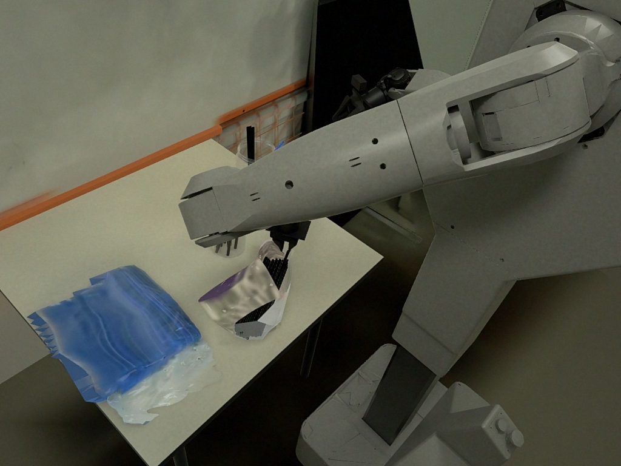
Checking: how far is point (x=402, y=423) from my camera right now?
Roughly 56.6 in.

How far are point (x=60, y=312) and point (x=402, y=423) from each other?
Roughly 39.1 in.

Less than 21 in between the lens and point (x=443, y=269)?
No.

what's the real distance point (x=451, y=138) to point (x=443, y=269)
Roughly 18.4 in.

